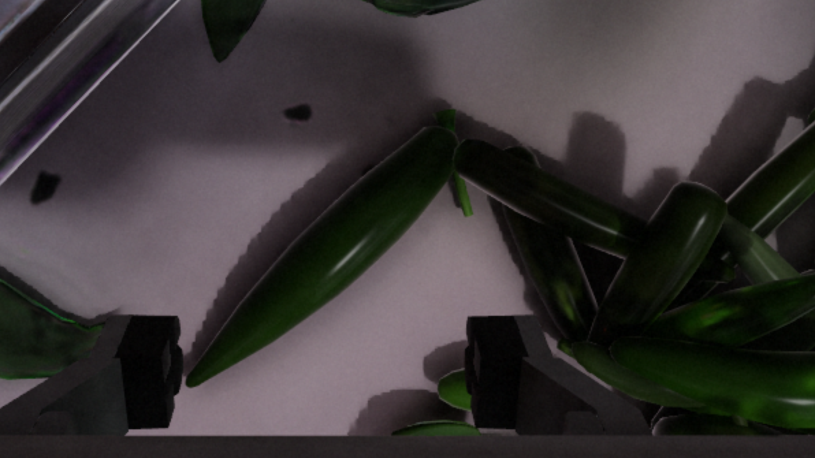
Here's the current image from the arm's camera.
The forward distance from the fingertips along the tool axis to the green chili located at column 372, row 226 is 8 cm.
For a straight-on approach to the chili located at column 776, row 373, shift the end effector 12 cm to the right and 4 cm down.
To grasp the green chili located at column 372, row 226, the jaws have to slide right.
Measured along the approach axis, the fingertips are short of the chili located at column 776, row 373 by 3 cm.
